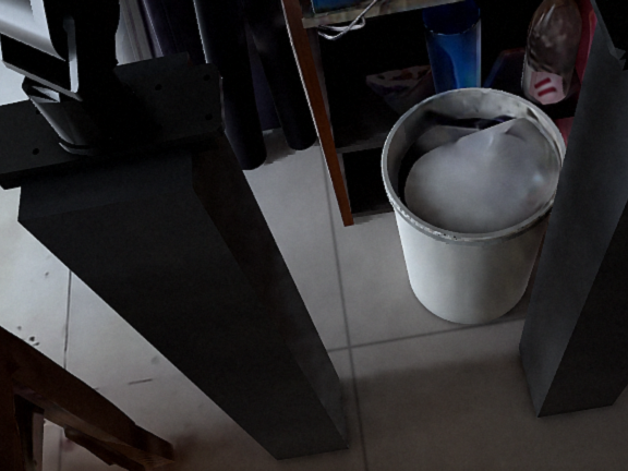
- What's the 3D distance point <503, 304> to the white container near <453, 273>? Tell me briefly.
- Looks like 0.7 ft.
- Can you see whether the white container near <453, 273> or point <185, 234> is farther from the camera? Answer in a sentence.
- That's the white container near <453, 273>.
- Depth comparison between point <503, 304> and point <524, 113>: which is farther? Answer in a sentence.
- Point <503, 304> is the farther one.
